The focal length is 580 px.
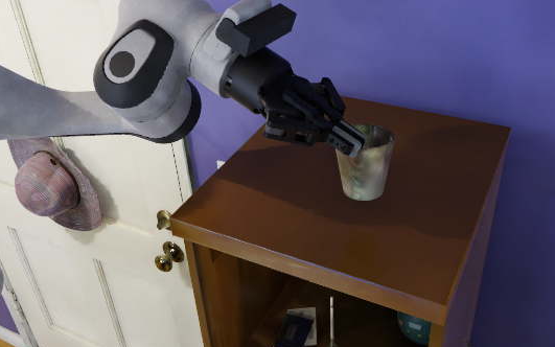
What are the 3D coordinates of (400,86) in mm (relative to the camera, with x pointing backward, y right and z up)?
(-996, 212, 150)

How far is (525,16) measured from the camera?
839 millimetres

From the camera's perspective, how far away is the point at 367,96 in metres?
1.039

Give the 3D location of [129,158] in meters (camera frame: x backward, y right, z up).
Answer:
(-1.488, -0.377, 0.039)

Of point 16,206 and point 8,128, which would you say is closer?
point 8,128

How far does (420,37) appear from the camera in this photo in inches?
36.65

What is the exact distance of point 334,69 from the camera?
1.039 meters

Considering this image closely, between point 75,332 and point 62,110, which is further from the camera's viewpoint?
point 75,332

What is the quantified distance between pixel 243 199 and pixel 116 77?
0.800ft

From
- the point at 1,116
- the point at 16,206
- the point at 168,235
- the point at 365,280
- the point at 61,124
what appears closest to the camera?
the point at 365,280

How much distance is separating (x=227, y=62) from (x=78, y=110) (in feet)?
0.846

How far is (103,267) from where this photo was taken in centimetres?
185.2

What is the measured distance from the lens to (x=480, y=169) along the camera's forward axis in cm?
83.3

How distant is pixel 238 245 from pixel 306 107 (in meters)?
0.205

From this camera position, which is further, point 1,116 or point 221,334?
point 221,334

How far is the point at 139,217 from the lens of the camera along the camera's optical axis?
161.2 cm

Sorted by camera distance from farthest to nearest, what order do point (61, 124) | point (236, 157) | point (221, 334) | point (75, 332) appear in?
point (75, 332) → point (221, 334) → point (236, 157) → point (61, 124)

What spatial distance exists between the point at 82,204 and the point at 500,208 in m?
1.139

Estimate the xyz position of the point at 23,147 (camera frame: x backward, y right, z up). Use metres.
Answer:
(-1.645, -0.713, 0.072)

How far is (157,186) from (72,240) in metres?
0.514

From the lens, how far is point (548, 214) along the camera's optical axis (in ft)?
3.283

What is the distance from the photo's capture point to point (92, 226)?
1.700 metres

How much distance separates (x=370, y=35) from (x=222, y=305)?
51.0cm
